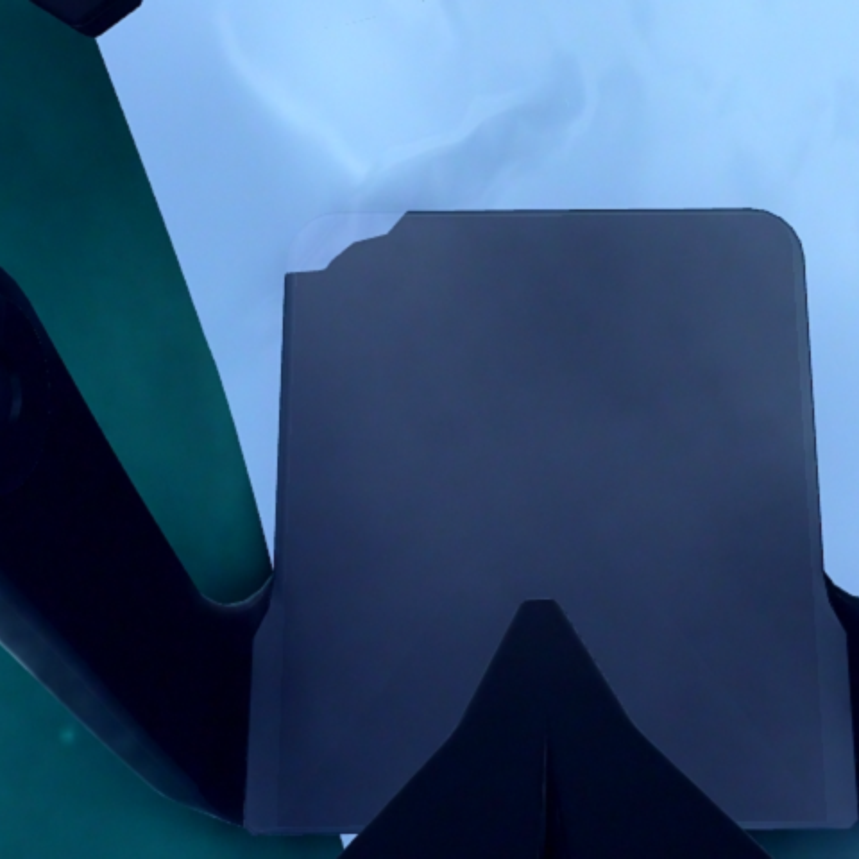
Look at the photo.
| TCP to the point at <770, 573> along tool axis | 9 centimetres |
| distance from fingertips to the point at <306, 655> | 12 centimetres |
| the point at <111, 471> distance from fingertips | 9 centimetres |
| the point at <770, 573> sideways correction | 5 centimetres right |
